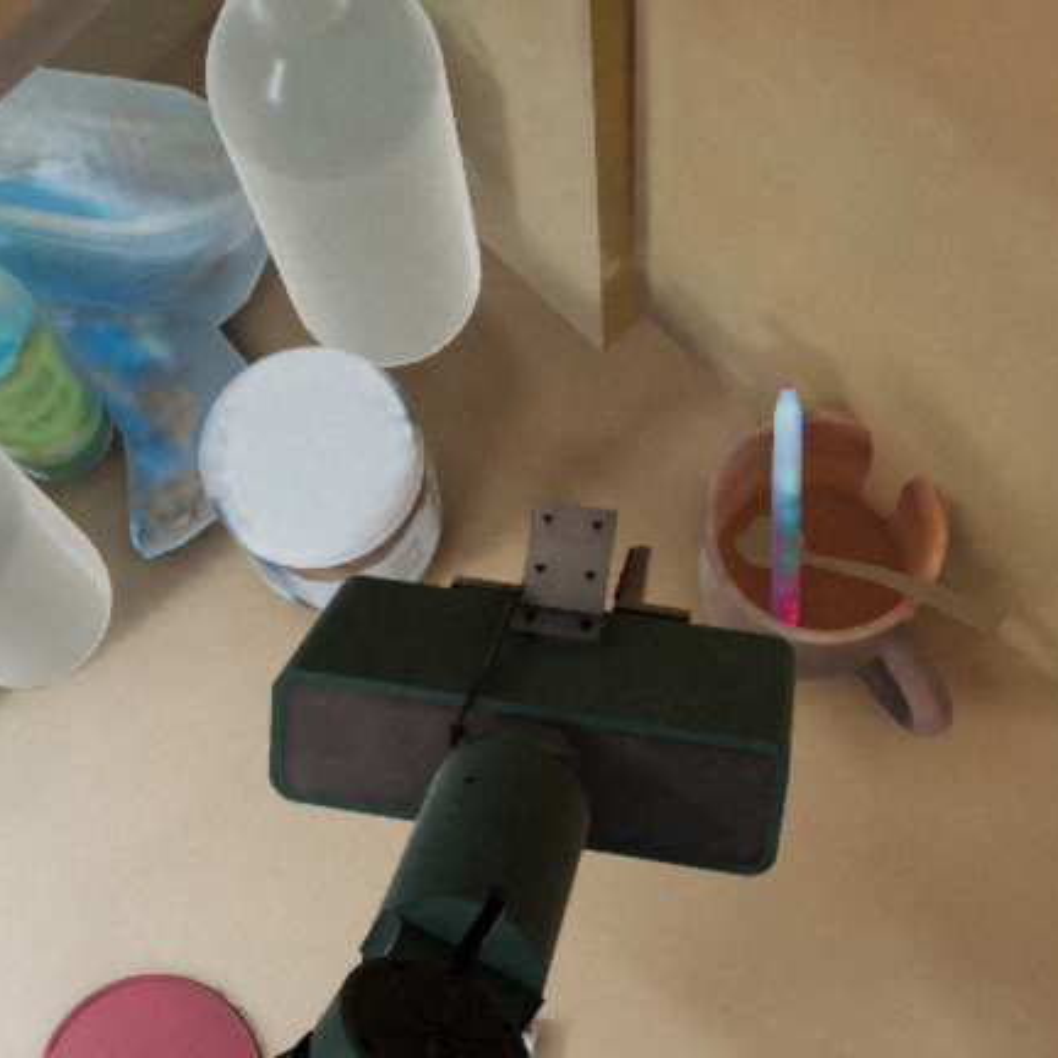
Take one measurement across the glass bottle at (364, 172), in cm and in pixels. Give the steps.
Physical size ≈ 8.2 cm
Endpoints: (247, 195), (460, 154)
Apparent size = √((460 - 247)² + (195 - 154)²) = 217 px
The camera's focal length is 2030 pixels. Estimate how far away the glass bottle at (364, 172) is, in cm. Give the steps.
Distance = focal length × physical size / apparent size = 2030 × 8.2 / 217 = 76.7 cm
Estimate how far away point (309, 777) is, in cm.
61.5
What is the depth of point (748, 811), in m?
0.592
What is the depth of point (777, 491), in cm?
77.8
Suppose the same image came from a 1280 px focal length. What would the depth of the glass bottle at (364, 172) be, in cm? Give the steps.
Distance = focal length × physical size / apparent size = 1280 × 8.2 / 217 = 48.4 cm
